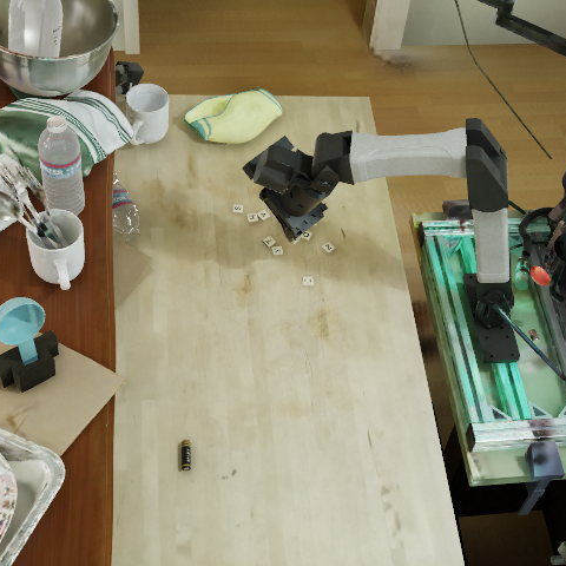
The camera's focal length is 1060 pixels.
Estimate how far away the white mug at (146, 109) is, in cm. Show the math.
True size ≈ 11.5 cm
Edge pixels: (146, 84), (146, 143)
Size in the image = 143 - 84 = 59 px
Distance = focal length * true size / size in the image = 1060 * 11.5 / 59 = 206.6 cm
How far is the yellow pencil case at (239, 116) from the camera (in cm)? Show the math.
True size ≈ 19.4 cm
Edge pixels: (191, 128), (281, 107)
Size in the image = sqrt((281 - 191)^2 + (128 - 107)^2) = 92 px
Distance = focal length * true size / size in the image = 1060 * 19.4 / 92 = 223.5 cm
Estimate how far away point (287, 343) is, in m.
1.855
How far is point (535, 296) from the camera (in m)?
2.079
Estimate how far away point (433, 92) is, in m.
3.675
